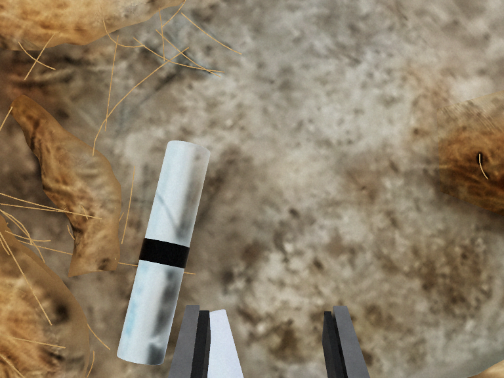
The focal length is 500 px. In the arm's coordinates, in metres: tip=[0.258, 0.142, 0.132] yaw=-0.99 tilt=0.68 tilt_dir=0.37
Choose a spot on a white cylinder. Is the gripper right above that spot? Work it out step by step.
White cylinder: pixel (149, 304)
Spot straight below the gripper: (235, 306)
Error right in the image ≈ -0.036 m
Error up in the image ≈ 0.003 m
Image right, in the arm's axes = (cos(yaw), sin(yaw)) = (cos(-0.99), sin(-0.99)) = (0.549, -0.836)
Image up, in the arm's axes = (-sin(yaw), cos(yaw)) = (0.836, 0.549)
Move = error right * image right + error up * image up = -0.036 * (0.549, -0.836) + 0.003 * (0.836, 0.549) = (-0.017, 0.032) m
Goal = tip + move = (0.258, 0.142) + (-0.017, 0.032) = (0.241, 0.174) m
Length of the move = sqrt((-0.017)^2 + 0.032^2) = 0.036 m
Lined up (within 0.02 m)? 0.036 >= 0.02, so no
